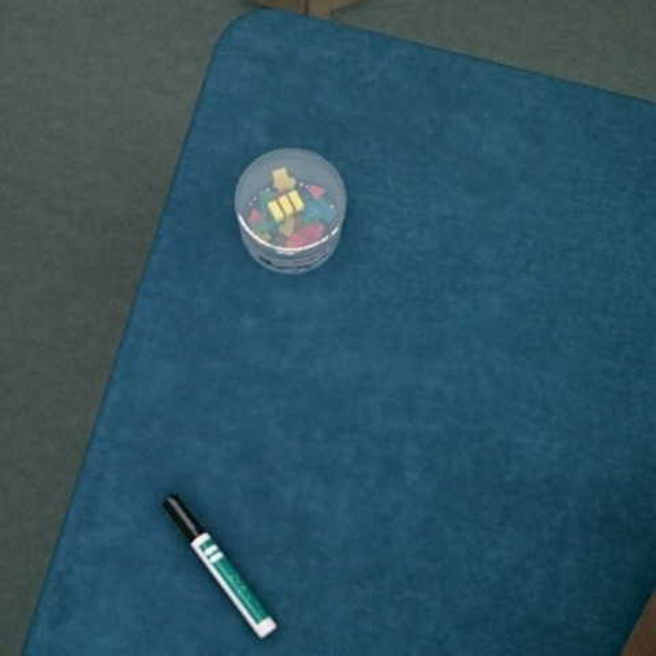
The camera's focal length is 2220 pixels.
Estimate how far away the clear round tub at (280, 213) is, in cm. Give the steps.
Actual size ≈ 11.5 cm
Edge pixels: (291, 149), (291, 274)
Apparent size = 274 - 149 = 125 px
Depth = focal length * actual size / apparent size = 2220 * 11.5 / 125 = 204.2 cm
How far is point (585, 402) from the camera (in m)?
1.955
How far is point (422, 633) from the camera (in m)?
1.908
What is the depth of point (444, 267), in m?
1.999
